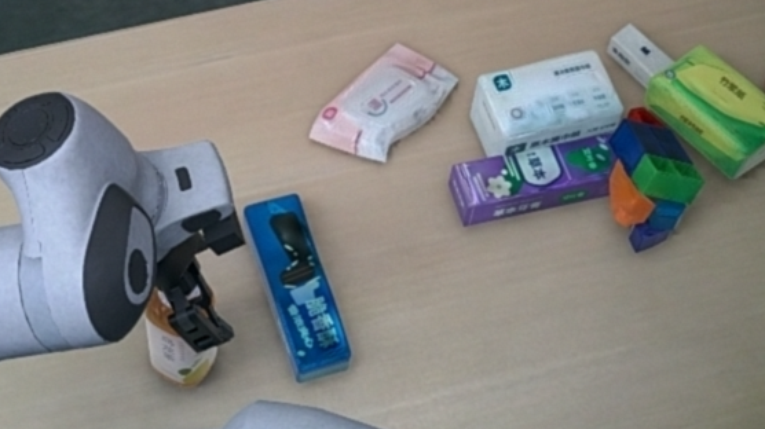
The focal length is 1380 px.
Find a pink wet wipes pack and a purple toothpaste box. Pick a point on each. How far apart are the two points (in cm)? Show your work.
Pink wet wipes pack: pixel (361, 118), depth ≈ 157.8 cm
Purple toothpaste box: pixel (593, 164), depth ≈ 153.0 cm
Difference in the image plane ≈ 26.0 cm
Depth difference = 157.8 - 153.0 = 4.8 cm
Distance = sqrt(difference in the image plane^2 + depth difference^2) = sqrt(26.0^2 + 4.8^2) = 26.4 cm
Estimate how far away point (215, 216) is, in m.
1.077
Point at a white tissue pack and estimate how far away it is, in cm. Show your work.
Position in the image: (585, 99)
Edge pixels: (471, 119), (613, 88)
Size in pixels = sqrt((613 - 471)^2 + (119 - 88)^2) = 145 px
Real size ≈ 16.5 cm
Distance from the camera = focal length * real size / size in pixels = 1380 * 16.5 / 145 = 157.0 cm
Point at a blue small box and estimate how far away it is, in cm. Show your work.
Position in the image: (319, 336)
Edge pixels: (267, 199), (326, 375)
Size in pixels = sqrt((326 - 267)^2 + (375 - 199)^2) = 186 px
Real size ≈ 20.3 cm
Distance from the camera = focal length * real size / size in pixels = 1380 * 20.3 / 186 = 150.6 cm
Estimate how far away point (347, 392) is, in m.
1.409
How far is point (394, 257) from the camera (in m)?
1.503
